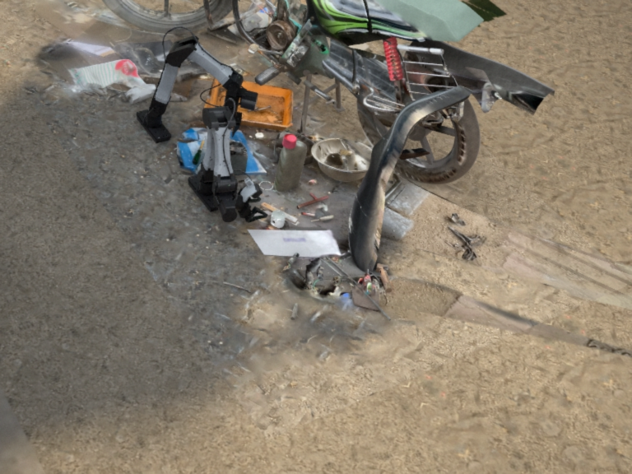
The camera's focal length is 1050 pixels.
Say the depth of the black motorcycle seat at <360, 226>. Its depth is about 3.96 metres.
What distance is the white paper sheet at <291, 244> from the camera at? The depth is 3.98 metres.
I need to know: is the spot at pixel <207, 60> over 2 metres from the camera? Yes
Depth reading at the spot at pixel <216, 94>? Looks like 4.62 metres.
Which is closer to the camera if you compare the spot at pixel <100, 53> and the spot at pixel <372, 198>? the spot at pixel <372, 198>
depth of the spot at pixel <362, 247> That's 3.95 metres.
